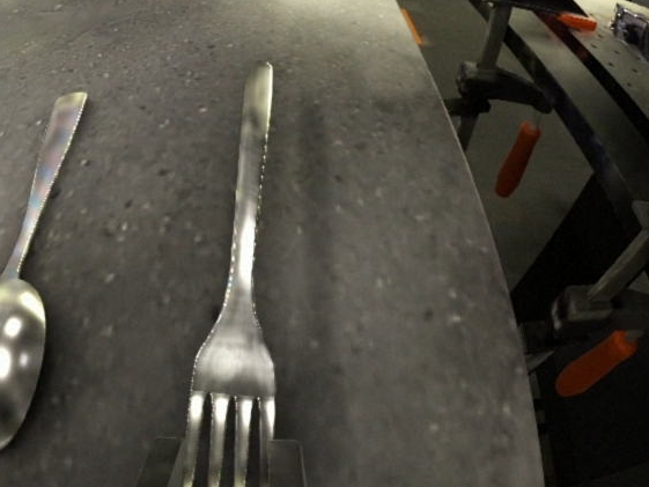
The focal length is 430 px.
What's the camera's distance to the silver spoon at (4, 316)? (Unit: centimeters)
11.2 cm.
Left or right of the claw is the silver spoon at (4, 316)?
Left.
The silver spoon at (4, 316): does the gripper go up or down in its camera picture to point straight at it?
Up.
